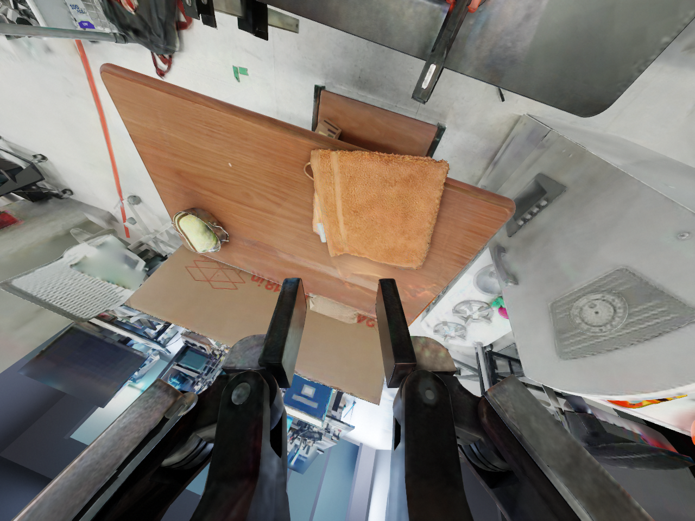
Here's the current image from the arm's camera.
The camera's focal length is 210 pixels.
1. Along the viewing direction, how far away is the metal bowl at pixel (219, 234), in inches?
~16.9 in
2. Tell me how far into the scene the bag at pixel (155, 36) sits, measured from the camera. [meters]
~0.802 m
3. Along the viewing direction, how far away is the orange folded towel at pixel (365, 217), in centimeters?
~31.6 cm
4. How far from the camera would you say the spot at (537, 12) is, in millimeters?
~186 mm
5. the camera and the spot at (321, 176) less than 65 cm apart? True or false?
True
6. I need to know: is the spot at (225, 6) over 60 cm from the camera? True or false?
False
